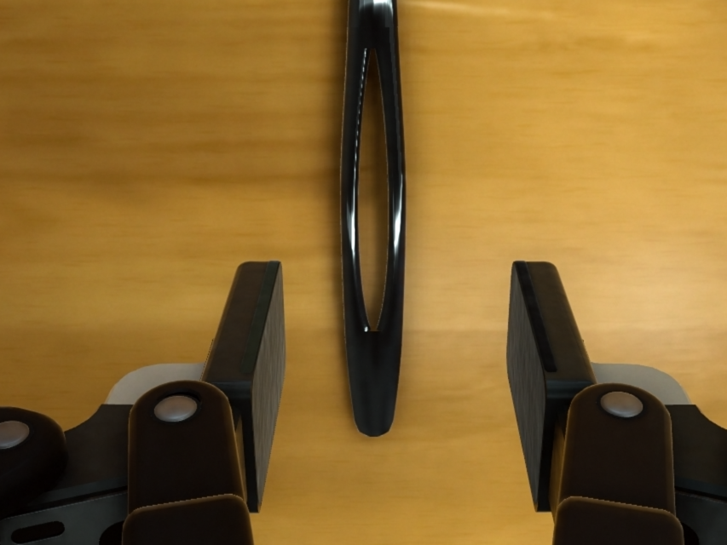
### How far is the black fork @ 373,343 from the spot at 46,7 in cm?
9.9cm

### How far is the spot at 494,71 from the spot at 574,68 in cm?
1.7cm

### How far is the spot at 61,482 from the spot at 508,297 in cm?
12.3cm

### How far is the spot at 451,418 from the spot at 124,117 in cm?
10.0cm

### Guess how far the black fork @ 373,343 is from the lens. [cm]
20.4cm

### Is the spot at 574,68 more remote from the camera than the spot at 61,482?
yes

